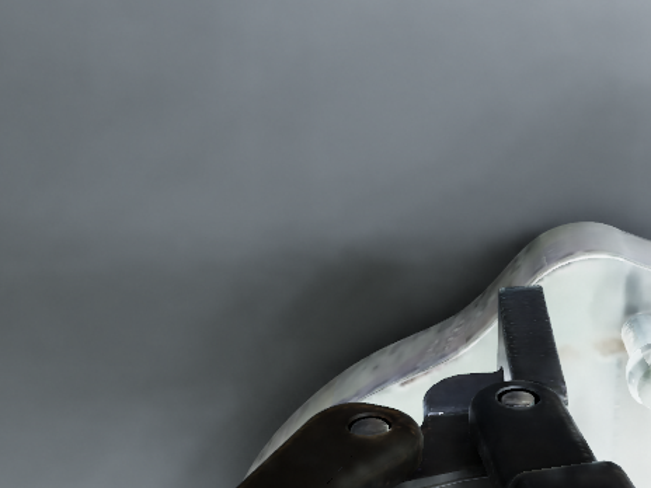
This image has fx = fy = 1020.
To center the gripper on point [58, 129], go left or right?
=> Left, I think.
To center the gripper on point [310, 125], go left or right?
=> Left, I think.
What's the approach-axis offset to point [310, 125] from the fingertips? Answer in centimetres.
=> Roughly 4.5 cm ahead of the tips.
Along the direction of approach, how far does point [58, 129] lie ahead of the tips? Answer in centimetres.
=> Roughly 4.5 cm ahead of the tips.
